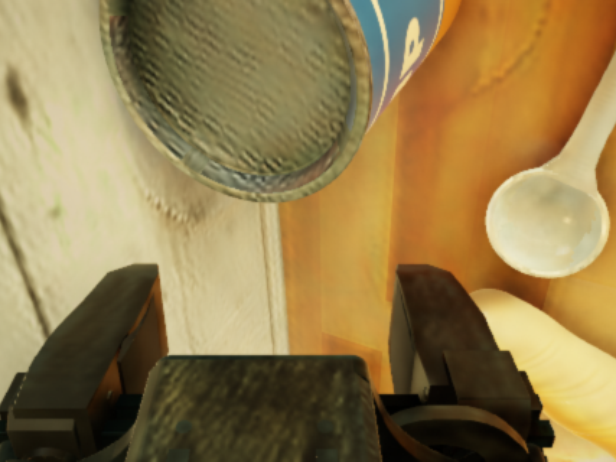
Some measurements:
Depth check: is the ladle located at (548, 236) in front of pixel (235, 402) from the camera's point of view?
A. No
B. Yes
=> A.
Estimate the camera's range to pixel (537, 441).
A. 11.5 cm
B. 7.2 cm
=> A.
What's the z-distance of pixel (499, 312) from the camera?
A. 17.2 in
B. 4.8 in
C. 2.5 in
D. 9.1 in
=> D.
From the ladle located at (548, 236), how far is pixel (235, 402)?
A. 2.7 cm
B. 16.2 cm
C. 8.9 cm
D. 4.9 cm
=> B.
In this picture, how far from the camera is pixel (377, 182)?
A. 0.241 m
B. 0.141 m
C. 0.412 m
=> A.
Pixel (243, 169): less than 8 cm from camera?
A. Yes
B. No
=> B.
